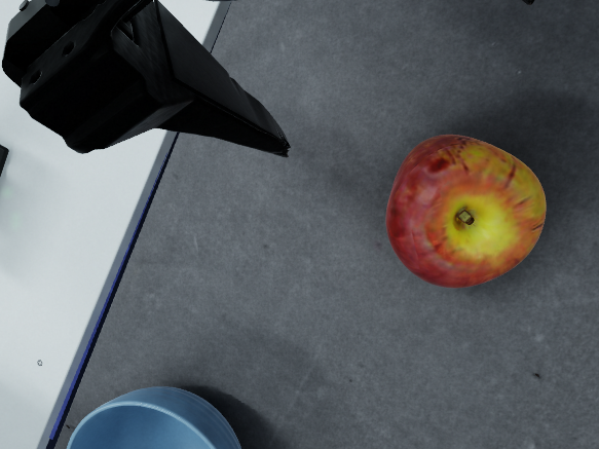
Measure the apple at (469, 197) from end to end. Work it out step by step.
Real span ≈ 6.8 cm
Opposite edges: (440, 286), (488, 143)
Apparent span = √((488 - 440)² + (286 - 143)²) = 151 px
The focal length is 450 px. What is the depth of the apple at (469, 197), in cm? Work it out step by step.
Distance = focal length × real span / apparent span = 450 × 6.8 / 151 = 20.3 cm
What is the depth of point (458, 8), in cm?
24.1
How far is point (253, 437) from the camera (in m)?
0.307
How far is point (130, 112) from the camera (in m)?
0.111
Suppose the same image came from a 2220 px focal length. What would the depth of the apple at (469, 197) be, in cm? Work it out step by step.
Distance = focal length × real span / apparent span = 2220 × 6.8 / 151 = 100.0 cm
